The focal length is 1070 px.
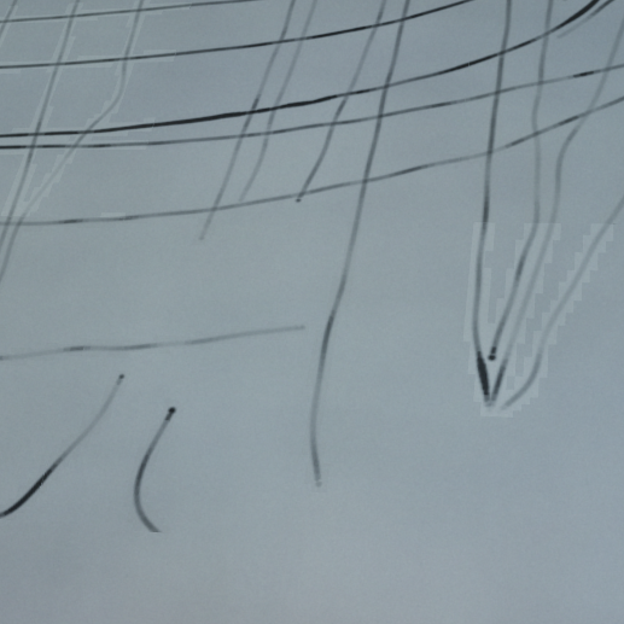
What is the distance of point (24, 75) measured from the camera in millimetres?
373

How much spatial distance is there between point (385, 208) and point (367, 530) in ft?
0.328

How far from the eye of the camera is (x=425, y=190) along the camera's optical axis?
0.313 m

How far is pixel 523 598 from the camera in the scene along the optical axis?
240mm

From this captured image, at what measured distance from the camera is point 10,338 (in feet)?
1.009

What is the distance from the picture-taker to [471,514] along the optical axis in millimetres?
254

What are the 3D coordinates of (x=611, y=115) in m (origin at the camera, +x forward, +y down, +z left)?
(0.317, -0.058, -0.088)

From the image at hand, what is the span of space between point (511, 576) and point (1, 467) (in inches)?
5.34

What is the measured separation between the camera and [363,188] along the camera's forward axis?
0.317 metres

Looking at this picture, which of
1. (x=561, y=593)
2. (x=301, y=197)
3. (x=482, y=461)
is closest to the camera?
(x=561, y=593)

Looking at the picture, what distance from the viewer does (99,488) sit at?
0.275 meters

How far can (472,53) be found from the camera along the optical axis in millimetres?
341

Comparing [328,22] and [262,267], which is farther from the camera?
[328,22]

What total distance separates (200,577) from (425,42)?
18.8 cm

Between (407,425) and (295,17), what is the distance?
16.3cm

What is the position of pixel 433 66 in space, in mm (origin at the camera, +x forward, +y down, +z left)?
(341, -78, -39)

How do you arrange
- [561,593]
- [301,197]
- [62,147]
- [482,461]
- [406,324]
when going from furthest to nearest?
[62,147] > [301,197] > [406,324] > [482,461] > [561,593]

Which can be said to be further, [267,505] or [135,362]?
[135,362]

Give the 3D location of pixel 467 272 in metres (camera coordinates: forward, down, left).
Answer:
(0.294, -0.011, -0.043)

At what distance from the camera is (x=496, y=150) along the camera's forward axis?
317 mm

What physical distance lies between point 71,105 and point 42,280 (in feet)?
0.240

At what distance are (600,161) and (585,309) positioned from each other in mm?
52

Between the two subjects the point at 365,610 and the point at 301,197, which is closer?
the point at 365,610
